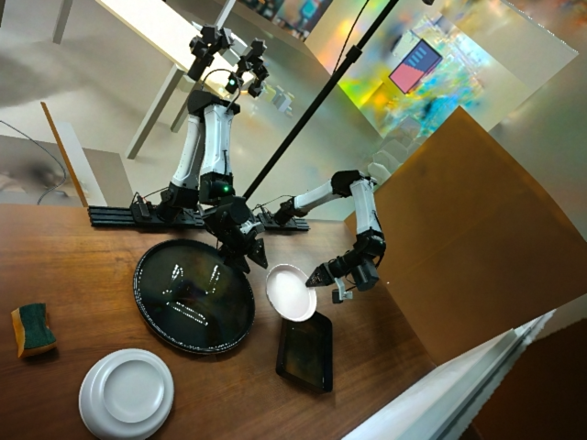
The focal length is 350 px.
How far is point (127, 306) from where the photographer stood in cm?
85.5

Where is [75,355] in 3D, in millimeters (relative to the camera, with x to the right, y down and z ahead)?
(-445, 277, 722)

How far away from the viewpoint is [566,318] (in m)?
1.17

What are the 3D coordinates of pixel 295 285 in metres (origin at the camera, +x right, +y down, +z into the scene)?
(0.007, 0.208, 1.120)

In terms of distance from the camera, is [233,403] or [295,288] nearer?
[233,403]

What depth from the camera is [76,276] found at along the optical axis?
0.83m

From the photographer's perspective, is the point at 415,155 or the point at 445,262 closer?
the point at 445,262

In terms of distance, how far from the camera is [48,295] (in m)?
0.76

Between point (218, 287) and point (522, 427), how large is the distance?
0.80 metres

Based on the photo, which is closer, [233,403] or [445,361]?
[233,403]

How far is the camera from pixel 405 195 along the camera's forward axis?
1.68 meters

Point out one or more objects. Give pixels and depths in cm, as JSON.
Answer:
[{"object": "pinkish white plate", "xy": [286, 296], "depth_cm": 107.4}, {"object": "black rectangular tray", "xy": [304, 340], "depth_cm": 113.5}, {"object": "round black tray", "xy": [181, 284], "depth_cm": 98.1}]

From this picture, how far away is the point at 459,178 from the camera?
59.28 inches

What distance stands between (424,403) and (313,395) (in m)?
0.34

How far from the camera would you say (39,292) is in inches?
29.73

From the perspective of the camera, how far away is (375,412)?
1136mm

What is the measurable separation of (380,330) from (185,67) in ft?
5.51

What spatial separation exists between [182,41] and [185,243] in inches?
63.49
